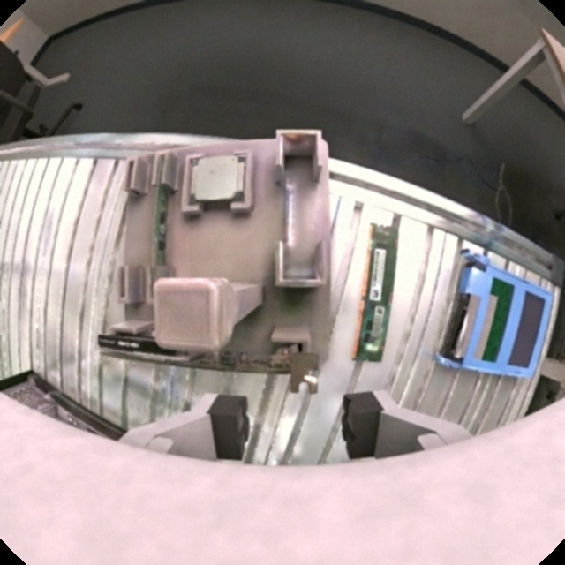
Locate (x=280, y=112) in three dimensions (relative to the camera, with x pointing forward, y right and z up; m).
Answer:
(1.058, -0.010, 0.799)

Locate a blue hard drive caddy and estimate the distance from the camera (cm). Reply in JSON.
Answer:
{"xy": [503, 339], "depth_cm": 20.9}

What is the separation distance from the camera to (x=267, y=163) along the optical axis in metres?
0.23

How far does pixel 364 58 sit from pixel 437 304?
1.52 meters

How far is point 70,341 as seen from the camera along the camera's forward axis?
0.836ft

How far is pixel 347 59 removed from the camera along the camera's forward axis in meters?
1.03

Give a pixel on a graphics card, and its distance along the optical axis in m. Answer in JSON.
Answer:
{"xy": [151, 348], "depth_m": 0.161}

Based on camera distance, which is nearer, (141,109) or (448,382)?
(448,382)

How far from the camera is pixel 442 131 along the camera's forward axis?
102.4 cm

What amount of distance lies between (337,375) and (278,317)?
0.272 ft

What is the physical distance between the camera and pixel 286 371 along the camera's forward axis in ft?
0.49

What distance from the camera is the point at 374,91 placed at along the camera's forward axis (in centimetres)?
103.4

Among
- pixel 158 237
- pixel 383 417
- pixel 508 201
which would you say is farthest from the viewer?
pixel 508 201

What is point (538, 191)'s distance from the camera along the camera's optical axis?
1.00 metres

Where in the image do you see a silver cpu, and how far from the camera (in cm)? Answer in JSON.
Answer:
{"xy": [224, 169], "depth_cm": 21.8}

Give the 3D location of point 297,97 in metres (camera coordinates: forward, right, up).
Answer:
(1.052, 0.070, 0.895)

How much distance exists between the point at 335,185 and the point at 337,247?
0.06 m

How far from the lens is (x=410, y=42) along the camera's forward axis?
39.73 inches

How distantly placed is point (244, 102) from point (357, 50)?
745 millimetres

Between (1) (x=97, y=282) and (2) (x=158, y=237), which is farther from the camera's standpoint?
(1) (x=97, y=282)

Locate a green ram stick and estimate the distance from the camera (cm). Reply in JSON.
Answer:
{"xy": [161, 203], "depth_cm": 21.8}
